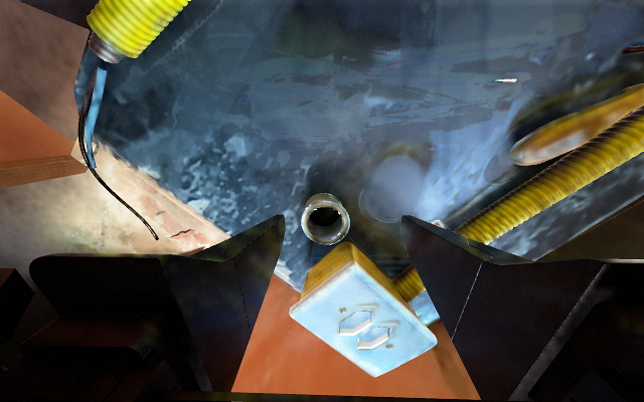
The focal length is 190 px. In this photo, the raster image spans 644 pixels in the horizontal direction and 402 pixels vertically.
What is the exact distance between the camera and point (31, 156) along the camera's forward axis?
0.887 meters

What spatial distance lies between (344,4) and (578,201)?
25.9 centimetres

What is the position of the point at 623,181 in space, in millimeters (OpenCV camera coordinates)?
(262, -17, 165)

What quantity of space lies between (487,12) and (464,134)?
7.7 centimetres

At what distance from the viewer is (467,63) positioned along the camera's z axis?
0.138 m

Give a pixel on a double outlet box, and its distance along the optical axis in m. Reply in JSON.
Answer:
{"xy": [379, 323], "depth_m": 0.157}

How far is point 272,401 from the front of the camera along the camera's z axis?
1.42 inches

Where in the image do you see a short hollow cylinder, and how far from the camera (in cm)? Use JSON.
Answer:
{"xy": [317, 234], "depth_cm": 17.2}

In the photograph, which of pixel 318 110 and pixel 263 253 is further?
pixel 318 110

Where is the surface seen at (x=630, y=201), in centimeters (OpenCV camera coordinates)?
(27.9, 0.0, 17.2)

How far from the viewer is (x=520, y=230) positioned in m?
0.185

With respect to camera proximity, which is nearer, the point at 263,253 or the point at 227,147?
the point at 263,253

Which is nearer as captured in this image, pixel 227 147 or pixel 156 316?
pixel 156 316

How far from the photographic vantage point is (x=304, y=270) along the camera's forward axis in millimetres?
210

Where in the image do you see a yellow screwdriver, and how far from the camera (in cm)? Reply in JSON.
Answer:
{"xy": [543, 137], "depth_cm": 13.3}

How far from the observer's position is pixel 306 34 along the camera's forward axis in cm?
13.4

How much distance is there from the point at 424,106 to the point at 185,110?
0.623 feet

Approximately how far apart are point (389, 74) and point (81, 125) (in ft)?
0.814

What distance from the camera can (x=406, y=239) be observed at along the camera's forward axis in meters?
0.102

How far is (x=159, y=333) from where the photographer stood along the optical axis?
0.132ft
